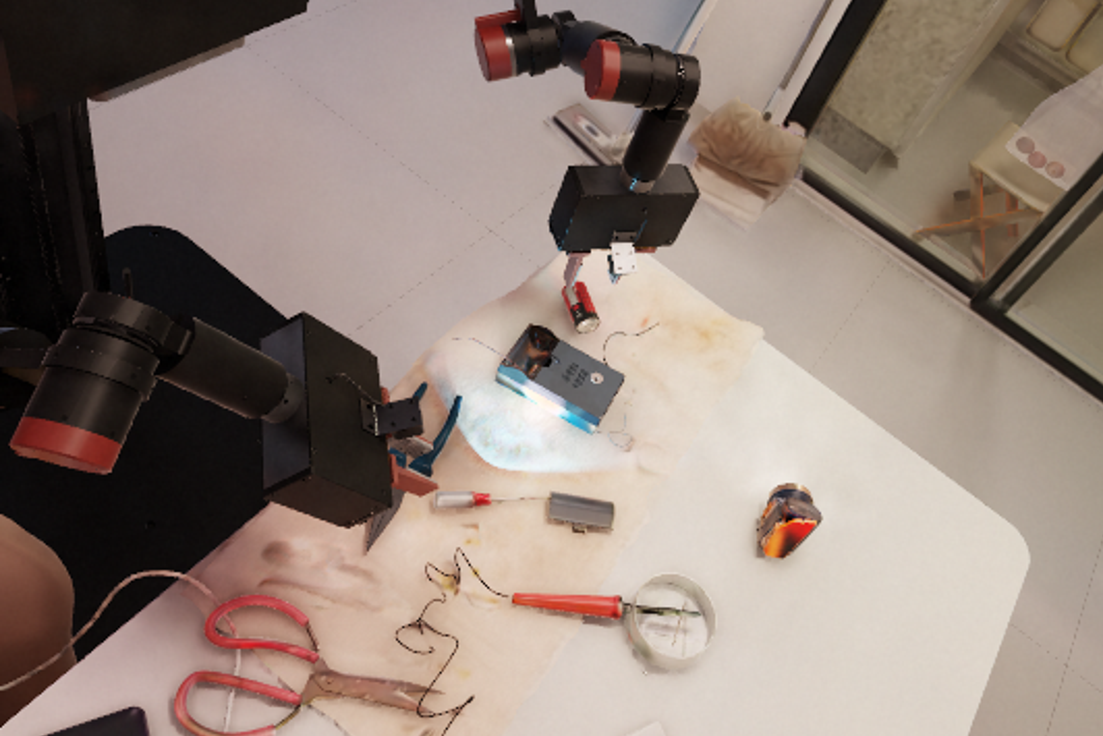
Out of the red handled scissors located at (399, 695) and the dark grey rectangular box located at (589, 380), closest to the camera is the red handled scissors.
At full length, the dark grey rectangular box located at (589, 380) measures close to 129 mm.
To fit around the dark grey rectangular box located at (589, 380), the fingers should spread 79 mm.
